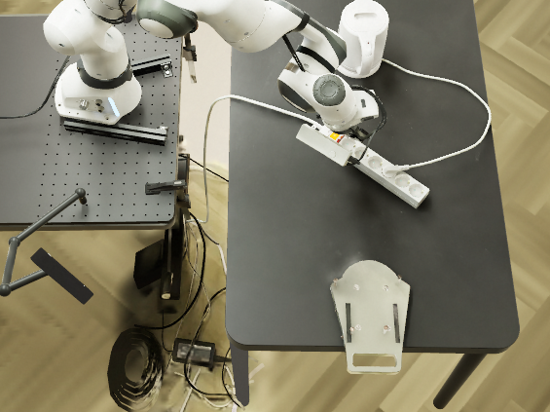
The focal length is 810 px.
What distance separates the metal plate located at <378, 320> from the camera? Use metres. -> 1.92
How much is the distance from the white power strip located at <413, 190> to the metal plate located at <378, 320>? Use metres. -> 0.36
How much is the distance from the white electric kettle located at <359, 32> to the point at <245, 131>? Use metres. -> 0.39
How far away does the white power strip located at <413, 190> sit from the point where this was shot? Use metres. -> 2.07
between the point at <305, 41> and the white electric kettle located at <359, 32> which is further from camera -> white electric kettle located at <359, 32>
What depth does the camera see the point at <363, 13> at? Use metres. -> 2.12
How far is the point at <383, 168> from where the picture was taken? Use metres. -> 2.07
